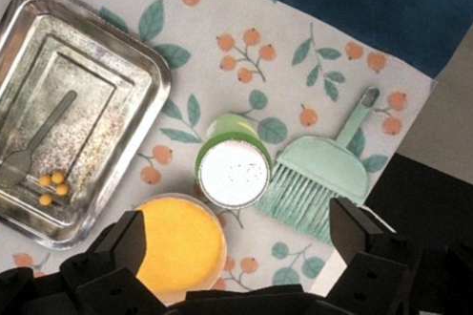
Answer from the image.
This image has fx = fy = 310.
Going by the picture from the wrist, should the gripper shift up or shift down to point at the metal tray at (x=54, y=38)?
up
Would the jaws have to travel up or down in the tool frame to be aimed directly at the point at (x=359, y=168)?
down
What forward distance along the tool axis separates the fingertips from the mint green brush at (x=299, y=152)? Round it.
21 centimeters
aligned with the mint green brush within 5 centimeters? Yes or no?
no
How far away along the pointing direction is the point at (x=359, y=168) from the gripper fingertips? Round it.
21 centimeters
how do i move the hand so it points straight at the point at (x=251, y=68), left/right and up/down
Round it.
2 centimeters to the right, 8 centimeters up
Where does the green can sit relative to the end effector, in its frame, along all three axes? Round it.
0 centimeters to the left, 0 centimeters up, 7 centimeters forward
